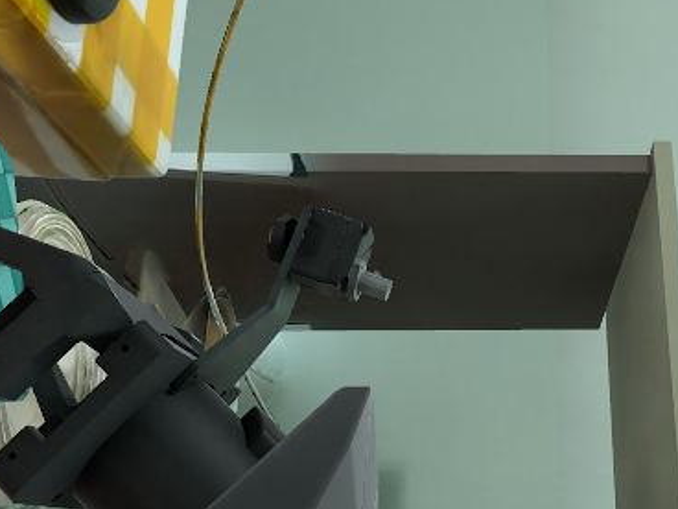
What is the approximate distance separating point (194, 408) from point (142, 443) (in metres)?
0.020

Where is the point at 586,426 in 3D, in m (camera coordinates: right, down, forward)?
(0.403, 0.282, 1.745)

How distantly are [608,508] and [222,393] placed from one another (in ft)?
4.622

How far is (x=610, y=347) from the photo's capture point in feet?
4.404

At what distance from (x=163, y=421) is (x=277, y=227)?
0.257 ft

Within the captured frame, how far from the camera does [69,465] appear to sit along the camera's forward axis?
350mm

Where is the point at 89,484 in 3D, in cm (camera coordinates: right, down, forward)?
(-7.9, 7.4, 36.1)

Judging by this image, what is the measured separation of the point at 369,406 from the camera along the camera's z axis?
9.8cm

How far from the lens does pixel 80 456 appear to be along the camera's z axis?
1.153 feet

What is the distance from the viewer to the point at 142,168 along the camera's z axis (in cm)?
70.7

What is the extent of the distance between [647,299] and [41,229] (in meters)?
0.697

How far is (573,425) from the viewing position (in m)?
1.749

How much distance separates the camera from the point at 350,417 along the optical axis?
0.090m

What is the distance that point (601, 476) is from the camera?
1.710 metres

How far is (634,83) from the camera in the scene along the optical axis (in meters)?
1.996

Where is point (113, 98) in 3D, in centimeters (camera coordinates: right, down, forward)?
(-12.4, -8.6, 63.0)
